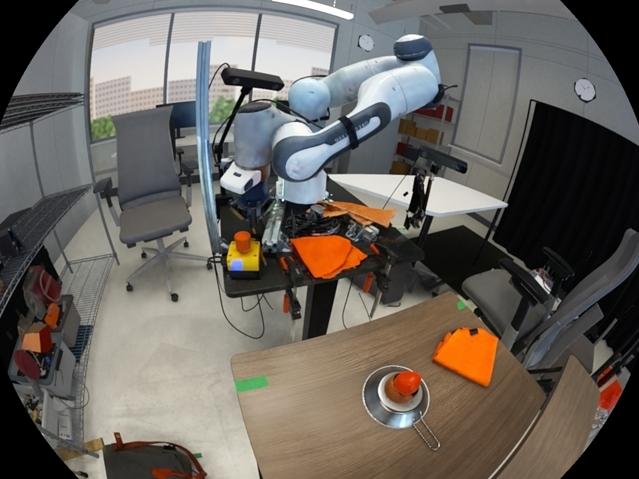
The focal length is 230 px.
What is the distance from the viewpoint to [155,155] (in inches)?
48.79

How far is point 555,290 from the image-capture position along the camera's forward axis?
77.6cm

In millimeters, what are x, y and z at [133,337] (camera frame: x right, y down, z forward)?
(-1087, 572, 974)

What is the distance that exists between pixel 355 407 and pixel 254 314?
109.6 cm

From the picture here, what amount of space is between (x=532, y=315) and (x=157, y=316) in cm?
209.2

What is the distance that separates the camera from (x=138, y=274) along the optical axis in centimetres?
127.3

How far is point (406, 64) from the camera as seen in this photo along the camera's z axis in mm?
419

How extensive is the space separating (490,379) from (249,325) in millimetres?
1197

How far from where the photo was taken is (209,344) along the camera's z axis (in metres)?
1.09

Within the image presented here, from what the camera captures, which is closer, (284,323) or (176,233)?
(284,323)

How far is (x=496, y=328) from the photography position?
75.0 centimetres

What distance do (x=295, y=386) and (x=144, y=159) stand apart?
5.317 ft

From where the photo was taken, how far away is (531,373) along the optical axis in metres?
0.35

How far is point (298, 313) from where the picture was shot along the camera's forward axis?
21.44 inches

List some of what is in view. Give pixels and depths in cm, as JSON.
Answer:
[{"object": "black cable coil", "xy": [310, 230], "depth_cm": 65.6}, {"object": "clamp", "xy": [292, 305], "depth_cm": 53.5}, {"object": "bag", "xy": [177, 460], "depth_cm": 45.7}, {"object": "orange cloth", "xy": [327, 263], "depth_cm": 57.4}, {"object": "grey office chair", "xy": [507, 291], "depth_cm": 92.6}, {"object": "steel frying pan", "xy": [371, 397], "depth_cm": 33.8}]

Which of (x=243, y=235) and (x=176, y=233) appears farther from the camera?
(x=176, y=233)

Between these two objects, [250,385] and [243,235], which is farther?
[243,235]

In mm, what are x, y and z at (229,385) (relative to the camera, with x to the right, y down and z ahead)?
(-432, 702, 912)
